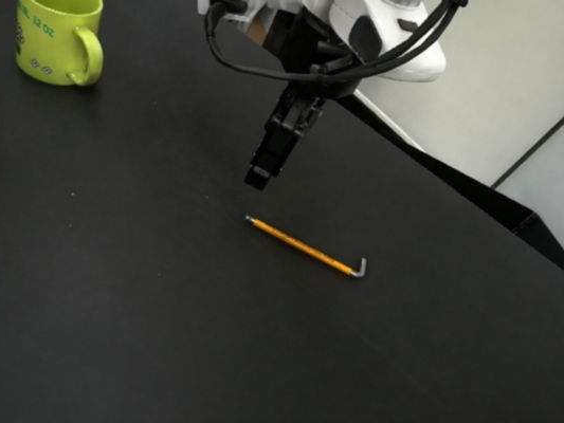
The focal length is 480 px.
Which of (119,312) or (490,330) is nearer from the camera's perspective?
(119,312)

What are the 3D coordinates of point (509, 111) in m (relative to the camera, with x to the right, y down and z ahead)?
(0.606, -0.267, 1.262)

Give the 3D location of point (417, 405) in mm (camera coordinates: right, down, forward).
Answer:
(140, 200, 490)

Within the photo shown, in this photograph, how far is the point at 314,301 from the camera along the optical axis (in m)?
0.523

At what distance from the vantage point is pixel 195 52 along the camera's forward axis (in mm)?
748

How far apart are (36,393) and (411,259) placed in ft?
1.501

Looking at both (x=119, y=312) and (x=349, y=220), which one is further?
(x=349, y=220)

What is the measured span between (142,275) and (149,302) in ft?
0.098

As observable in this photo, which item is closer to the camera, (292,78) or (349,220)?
(292,78)

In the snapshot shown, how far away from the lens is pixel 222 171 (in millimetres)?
598

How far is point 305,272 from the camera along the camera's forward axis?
1.791 feet

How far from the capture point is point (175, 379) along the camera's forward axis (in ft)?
1.336

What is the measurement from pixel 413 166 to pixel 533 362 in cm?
34.6

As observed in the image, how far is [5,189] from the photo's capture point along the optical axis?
458 mm

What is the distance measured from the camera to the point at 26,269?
1.367ft

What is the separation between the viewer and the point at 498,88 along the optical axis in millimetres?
1296

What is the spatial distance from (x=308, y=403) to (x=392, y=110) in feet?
4.554
